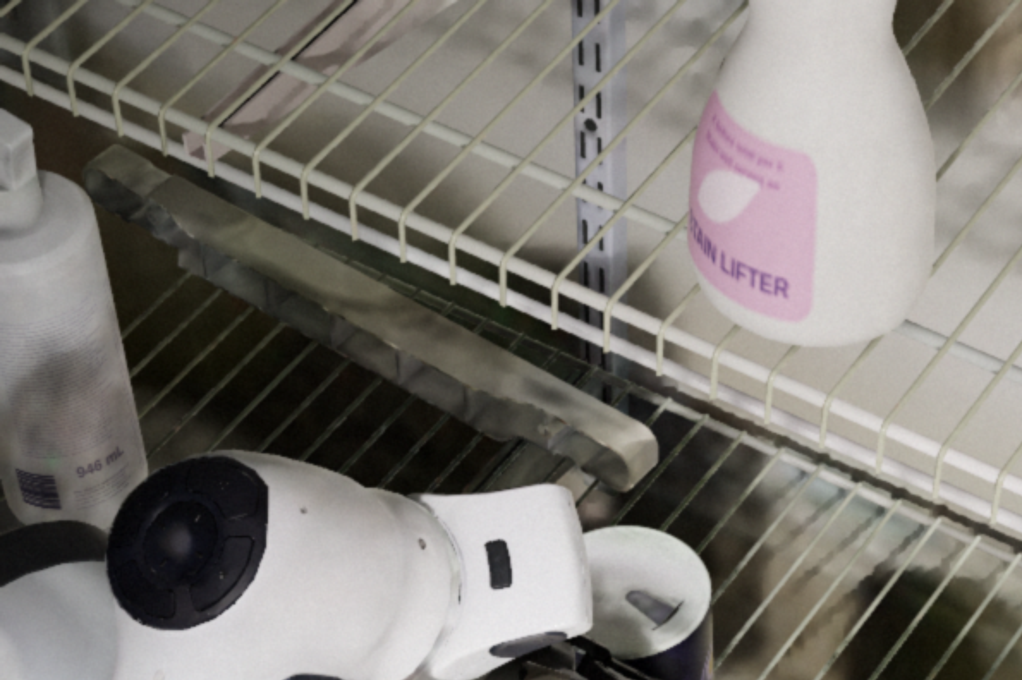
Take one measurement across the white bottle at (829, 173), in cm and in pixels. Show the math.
Real size ≈ 9.4 cm
Edge pixels: (690, 173), (936, 173)
Size in pixels = 936 − 690 = 246 px
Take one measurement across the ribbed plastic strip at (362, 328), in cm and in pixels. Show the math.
Real size ≈ 4.8 cm
Edge pixels: (347, 357), (386, 285)
Size in pixels = √((386 − 347)² + (357 − 285)²) = 82 px
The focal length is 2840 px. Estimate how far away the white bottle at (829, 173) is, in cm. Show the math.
Depth = focal length × real size ÷ size in pixels = 2840 × 9.4 ÷ 246 = 108.5 cm
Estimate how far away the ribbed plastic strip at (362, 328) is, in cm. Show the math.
Depth = focal length × real size ÷ size in pixels = 2840 × 4.8 ÷ 82 = 166.2 cm
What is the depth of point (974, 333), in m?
1.507
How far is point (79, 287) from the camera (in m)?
1.445
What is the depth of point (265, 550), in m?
1.057
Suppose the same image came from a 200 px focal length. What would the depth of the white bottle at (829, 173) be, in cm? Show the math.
Depth = focal length × real size ÷ size in pixels = 200 × 9.4 ÷ 246 = 7.6 cm
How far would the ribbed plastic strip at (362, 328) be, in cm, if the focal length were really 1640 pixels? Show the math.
Depth = focal length × real size ÷ size in pixels = 1640 × 4.8 ÷ 82 = 96.0 cm
